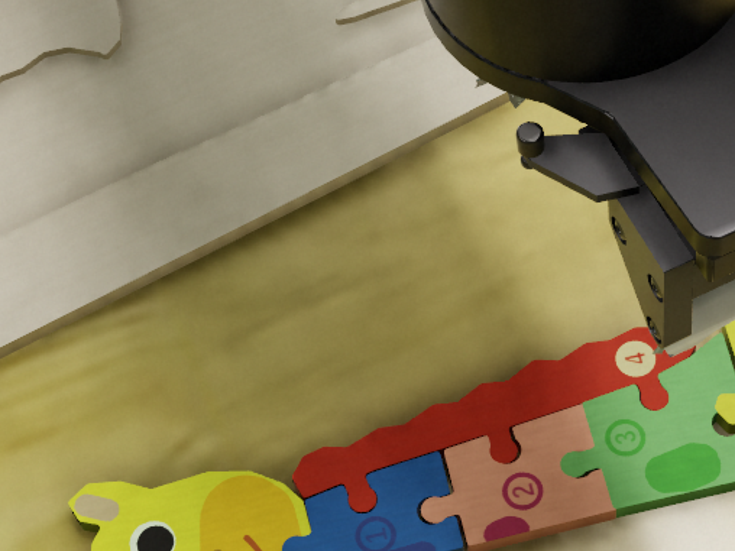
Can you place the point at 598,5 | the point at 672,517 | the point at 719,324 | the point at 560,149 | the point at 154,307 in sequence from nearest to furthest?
the point at 598,5 < the point at 560,149 < the point at 719,324 < the point at 672,517 < the point at 154,307

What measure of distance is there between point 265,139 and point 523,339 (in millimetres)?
92

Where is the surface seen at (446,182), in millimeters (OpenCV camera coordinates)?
(22, -25, 640)

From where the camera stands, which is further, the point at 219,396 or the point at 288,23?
the point at 288,23

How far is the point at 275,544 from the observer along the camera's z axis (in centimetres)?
58.7

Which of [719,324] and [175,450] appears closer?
[719,324]

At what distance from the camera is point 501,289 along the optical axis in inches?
24.54

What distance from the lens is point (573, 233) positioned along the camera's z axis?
0.630 metres

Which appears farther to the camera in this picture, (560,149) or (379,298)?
(379,298)

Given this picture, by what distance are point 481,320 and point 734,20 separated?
191 millimetres

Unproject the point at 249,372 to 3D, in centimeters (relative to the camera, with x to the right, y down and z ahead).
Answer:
(-3.1, 2.6, 61.7)

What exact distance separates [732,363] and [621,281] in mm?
38

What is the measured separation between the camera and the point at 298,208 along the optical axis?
0.640 meters

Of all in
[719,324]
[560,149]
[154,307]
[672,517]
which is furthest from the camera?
[154,307]

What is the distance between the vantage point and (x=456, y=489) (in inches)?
23.24

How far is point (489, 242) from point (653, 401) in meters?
0.066

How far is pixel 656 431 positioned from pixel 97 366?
0.488 feet

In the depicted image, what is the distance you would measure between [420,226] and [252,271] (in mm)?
47

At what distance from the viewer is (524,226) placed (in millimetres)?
632

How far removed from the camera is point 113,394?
0.617 m

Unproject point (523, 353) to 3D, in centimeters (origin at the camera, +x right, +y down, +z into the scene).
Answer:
(4.1, 2.1, 61.4)

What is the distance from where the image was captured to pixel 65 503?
23.75 inches

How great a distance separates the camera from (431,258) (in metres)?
0.629
